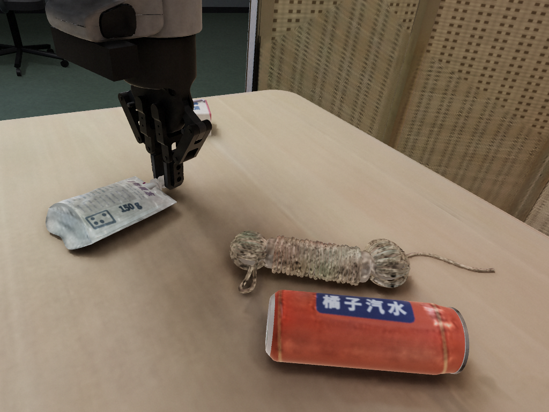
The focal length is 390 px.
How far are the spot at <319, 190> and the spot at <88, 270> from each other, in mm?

290 mm.

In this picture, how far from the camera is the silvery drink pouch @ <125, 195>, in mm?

411 mm.

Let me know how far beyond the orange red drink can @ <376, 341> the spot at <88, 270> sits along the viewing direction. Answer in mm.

86 mm.

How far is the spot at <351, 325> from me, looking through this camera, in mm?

275 mm.

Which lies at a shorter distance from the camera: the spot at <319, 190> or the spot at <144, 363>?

The spot at <144, 363>.

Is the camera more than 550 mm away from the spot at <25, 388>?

No.

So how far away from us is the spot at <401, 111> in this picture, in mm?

1232 mm.

